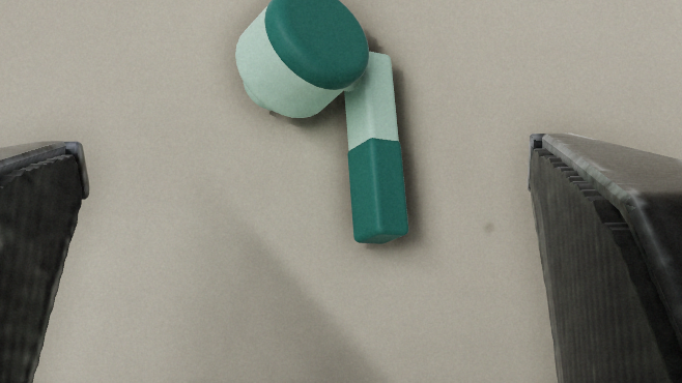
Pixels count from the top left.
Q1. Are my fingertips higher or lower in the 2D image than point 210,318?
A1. higher

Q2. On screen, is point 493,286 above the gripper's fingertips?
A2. no

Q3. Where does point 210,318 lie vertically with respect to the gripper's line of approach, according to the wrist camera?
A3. 28 mm down

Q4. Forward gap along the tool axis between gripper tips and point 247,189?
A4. 21 mm

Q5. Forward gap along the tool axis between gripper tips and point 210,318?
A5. 10 mm

